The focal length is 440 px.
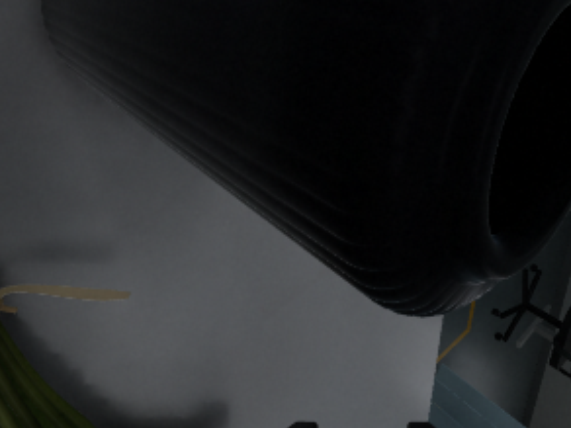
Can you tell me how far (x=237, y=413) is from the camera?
0.39 metres

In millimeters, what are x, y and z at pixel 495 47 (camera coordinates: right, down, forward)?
(30, -23, 54)

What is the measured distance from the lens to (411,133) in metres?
0.06

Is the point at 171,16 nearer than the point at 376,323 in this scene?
Yes

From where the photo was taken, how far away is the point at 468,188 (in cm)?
6.2

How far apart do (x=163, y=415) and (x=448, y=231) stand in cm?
31.5

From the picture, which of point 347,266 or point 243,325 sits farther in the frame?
point 243,325

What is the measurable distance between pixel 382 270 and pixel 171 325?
10.14 inches

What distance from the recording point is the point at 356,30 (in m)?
0.06

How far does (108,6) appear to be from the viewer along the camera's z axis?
0.414 feet

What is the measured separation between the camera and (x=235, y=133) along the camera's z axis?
85mm

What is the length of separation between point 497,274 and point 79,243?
0.718ft

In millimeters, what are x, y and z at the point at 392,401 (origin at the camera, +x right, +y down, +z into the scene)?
(141, 224, 579)

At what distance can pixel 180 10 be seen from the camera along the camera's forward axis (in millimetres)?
94

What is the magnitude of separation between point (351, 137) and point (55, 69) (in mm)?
188

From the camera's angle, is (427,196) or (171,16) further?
(171,16)

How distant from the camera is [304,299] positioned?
38.3cm
